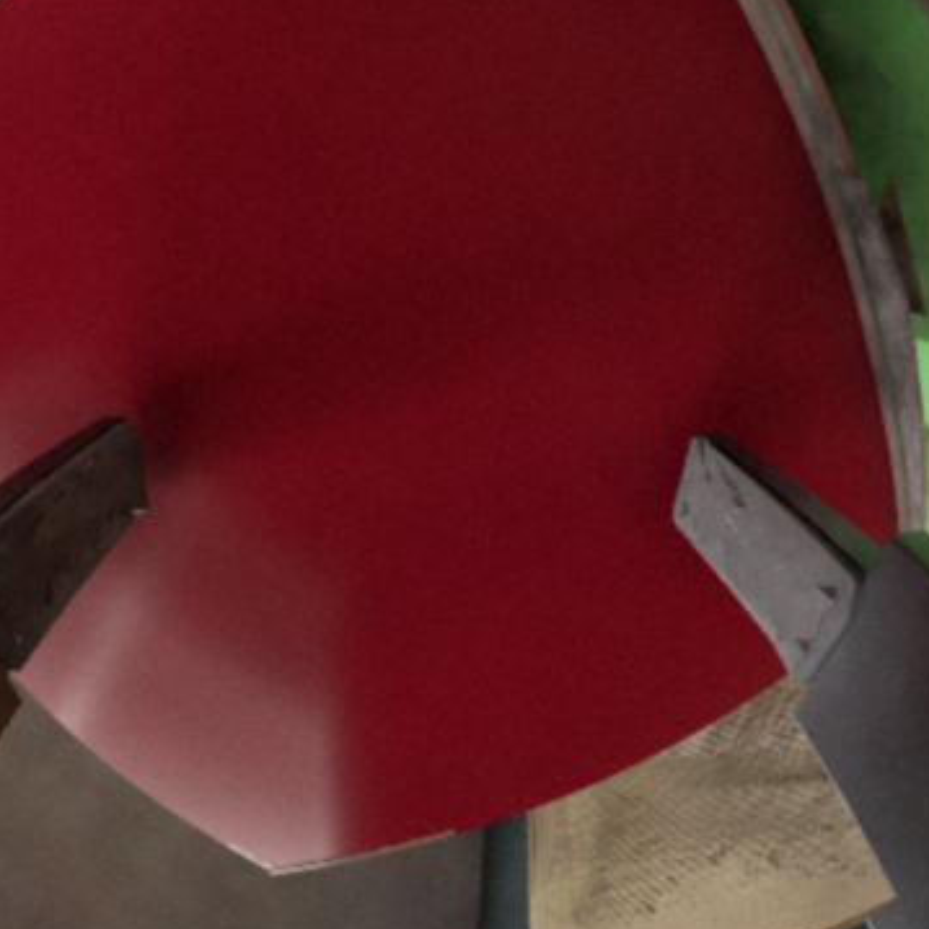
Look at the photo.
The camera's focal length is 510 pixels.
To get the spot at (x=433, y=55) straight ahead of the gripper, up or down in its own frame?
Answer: Up
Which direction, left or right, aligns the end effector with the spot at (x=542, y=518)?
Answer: Right
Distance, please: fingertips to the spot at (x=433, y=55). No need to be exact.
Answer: 6 cm
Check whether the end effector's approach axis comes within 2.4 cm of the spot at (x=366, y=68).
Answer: No
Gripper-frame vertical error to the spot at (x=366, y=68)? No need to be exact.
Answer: 6 cm up
